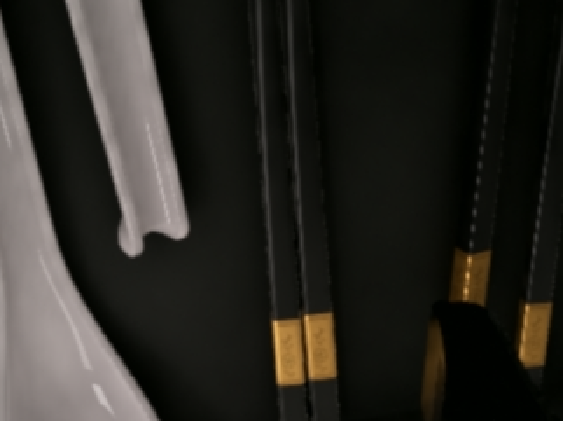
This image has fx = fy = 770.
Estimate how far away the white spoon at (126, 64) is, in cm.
14.7
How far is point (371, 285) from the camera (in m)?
0.183
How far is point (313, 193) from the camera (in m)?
0.164
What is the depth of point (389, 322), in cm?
18.8
